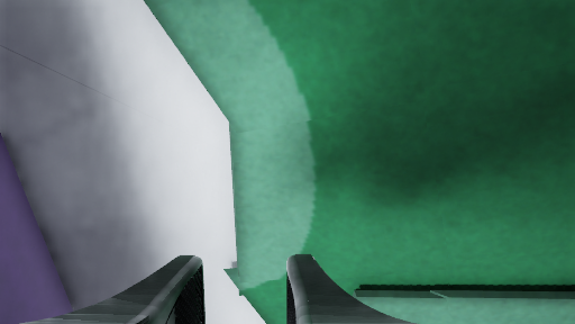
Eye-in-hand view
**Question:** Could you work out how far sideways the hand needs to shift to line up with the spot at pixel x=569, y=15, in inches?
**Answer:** Right: 3.2 in.

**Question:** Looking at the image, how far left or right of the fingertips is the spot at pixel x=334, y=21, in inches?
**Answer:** Right: 0.9 in.

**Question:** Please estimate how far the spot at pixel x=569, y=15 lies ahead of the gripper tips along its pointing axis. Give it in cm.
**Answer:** 0.5 cm.

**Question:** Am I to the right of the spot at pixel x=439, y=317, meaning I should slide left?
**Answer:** No.

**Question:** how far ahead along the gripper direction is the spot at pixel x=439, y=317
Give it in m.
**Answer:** 0.036 m.

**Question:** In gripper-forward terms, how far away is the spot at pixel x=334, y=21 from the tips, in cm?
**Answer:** 1.5 cm.

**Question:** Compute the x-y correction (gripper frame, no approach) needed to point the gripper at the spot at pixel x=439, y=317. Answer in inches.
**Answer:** Right: 2.5 in / down: 1.1 in.

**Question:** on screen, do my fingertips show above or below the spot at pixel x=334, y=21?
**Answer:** Below.

